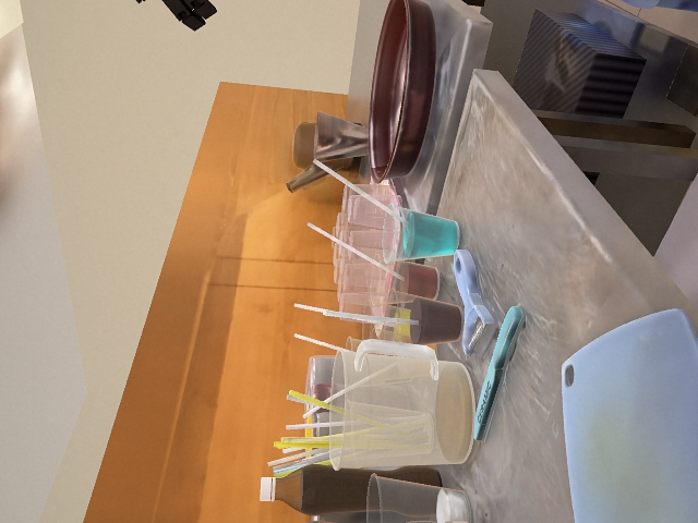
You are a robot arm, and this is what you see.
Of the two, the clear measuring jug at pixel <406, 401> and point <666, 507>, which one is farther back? The clear measuring jug at pixel <406, 401>.
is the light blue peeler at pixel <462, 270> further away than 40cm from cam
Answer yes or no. Yes.
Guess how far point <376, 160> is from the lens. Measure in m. Approximately 1.124m.
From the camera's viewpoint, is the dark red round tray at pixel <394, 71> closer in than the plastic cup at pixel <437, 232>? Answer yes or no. No.
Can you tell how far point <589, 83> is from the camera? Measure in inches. Approximately 39.8in.
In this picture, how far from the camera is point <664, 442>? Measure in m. Approximately 0.330m.
